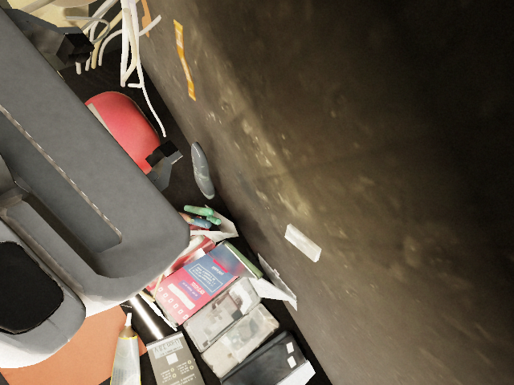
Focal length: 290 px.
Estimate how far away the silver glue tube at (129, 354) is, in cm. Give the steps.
Real size ~ 4.4 cm
Edges: (115, 354), (138, 354)
Size in pixels = 138 - 115 = 23 px
Depth = focal length * real size / size in pixels = 290 * 4.4 / 23 = 55.5 cm
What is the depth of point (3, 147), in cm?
12.6
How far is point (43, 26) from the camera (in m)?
0.172
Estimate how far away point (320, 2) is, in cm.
17.4
